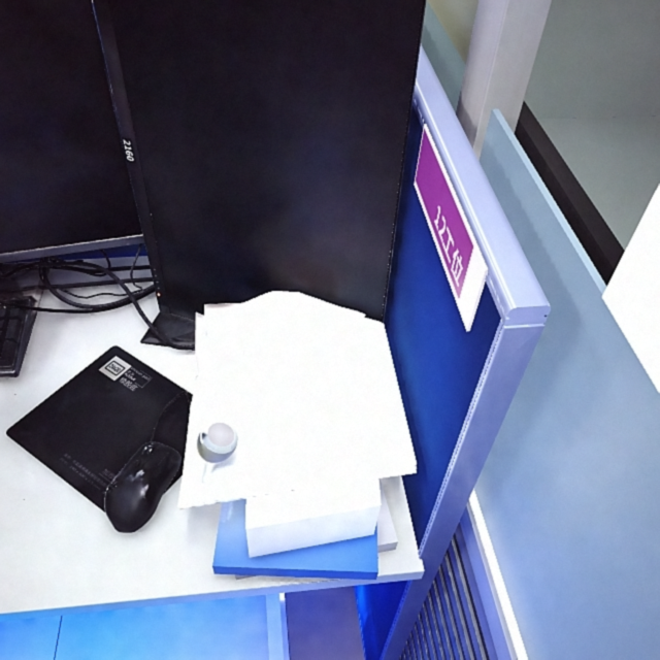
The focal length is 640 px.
Input: Estimate the camera's range to point (384,588). Give it in mm. Just the number.
Output: 1061
Input: What is the distance between point (361,505) and the black mouse at (152,482), measured point to point? Give it in mm. Just the number.
Output: 281
Input: Is it point (275,300) or the blue book at (335,564) that's closer to the camera?
Output: blue book at (335,564)
Input: am i right that point (136,331) is further from camera than the black mouse at (152,482)
Reply YES or NO.
Output: YES.
Input: What's the camera depth reading for point (288,243)? Give it in mm. Just the number.
Output: 836
